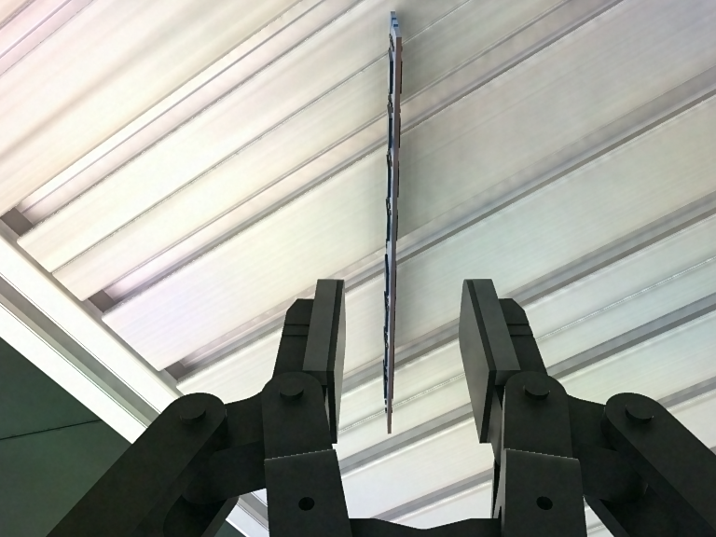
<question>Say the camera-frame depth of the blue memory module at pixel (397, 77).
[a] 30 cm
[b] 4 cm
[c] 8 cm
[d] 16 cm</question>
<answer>d</answer>
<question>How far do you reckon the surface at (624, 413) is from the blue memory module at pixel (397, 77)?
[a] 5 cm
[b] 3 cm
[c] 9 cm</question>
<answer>c</answer>
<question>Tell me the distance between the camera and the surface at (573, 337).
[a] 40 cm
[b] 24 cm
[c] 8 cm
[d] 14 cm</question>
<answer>b</answer>
